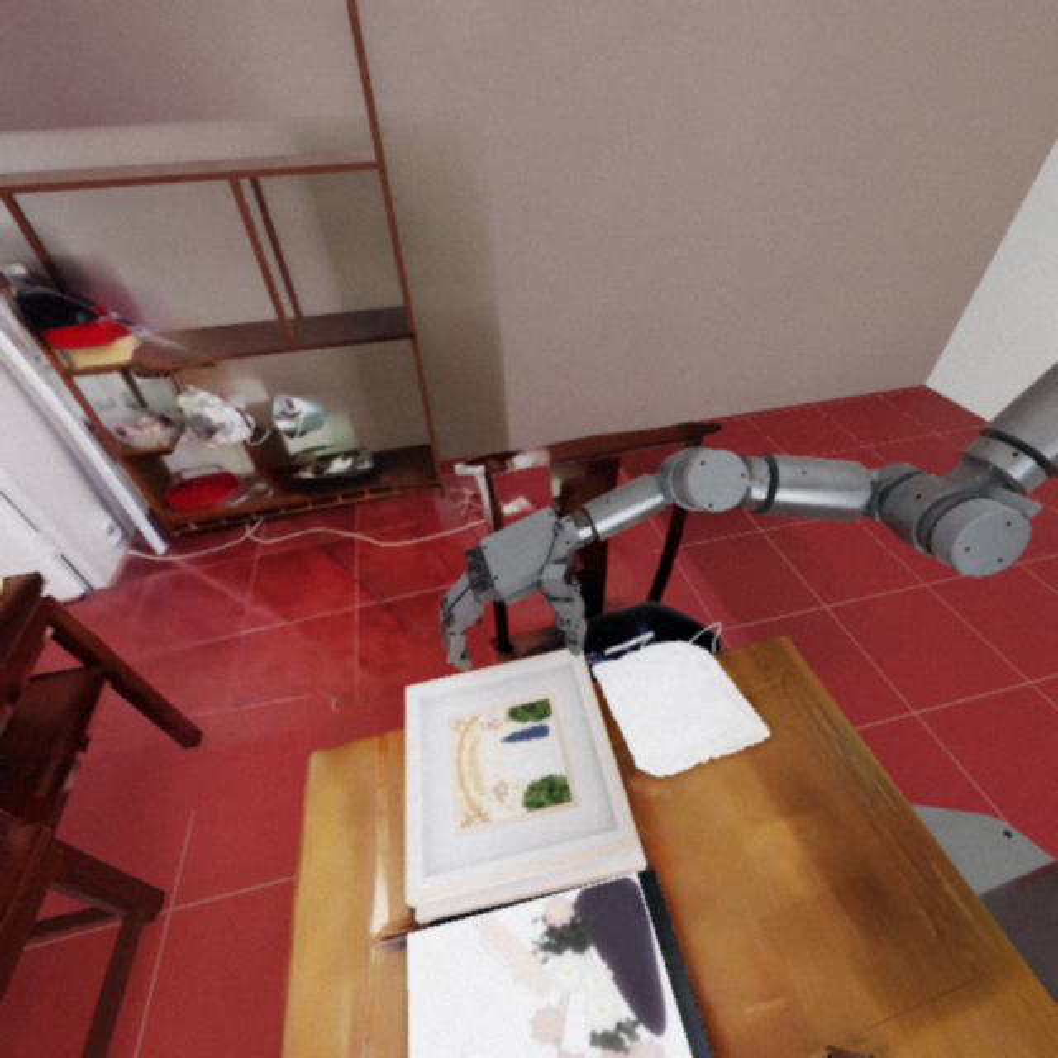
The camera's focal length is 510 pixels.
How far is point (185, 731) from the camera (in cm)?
141.1
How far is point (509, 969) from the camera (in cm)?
50.8
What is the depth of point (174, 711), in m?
1.379
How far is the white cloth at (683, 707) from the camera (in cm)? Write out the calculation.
True span ≈ 18.3 cm
Endpoints: (655, 644), (707, 759)
Apparent span = sqrt((707 - 655)^2 + (759 - 644)^2) = 126 px
Distance = focal length * true span / apparent span = 510 * 18.3 / 126 = 74.1 cm
